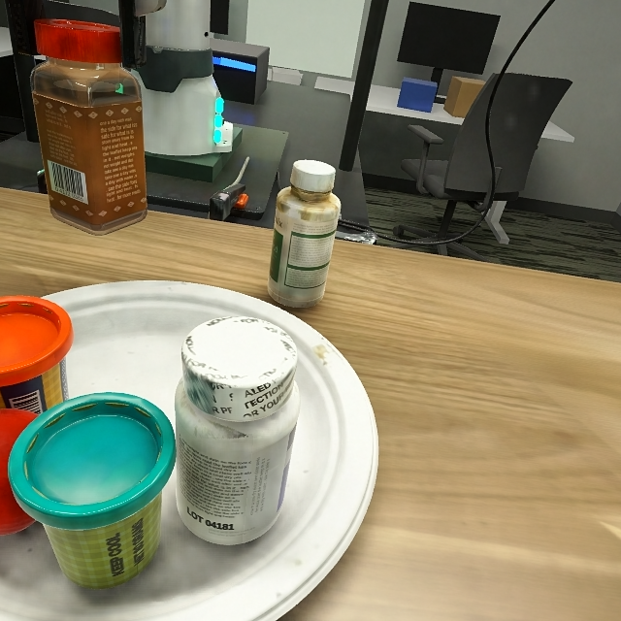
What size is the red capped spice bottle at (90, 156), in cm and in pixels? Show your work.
Actual span ~ 8.9 cm
Opposite edges: (84, 62), (96, 235)
Span in pixels = sqrt((96 - 84)**2 + (235 - 62)**2) = 173 px
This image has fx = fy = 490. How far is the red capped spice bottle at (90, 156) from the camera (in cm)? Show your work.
Distance = focal length * actual span / span in pixels = 490 * 8.9 / 173 = 25.2 cm
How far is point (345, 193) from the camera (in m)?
0.825
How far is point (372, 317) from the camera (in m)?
0.349
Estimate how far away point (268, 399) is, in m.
0.159
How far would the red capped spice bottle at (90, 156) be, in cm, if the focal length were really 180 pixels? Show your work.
Distance = focal length * actual span / span in pixels = 180 * 8.9 / 173 = 9.3 cm
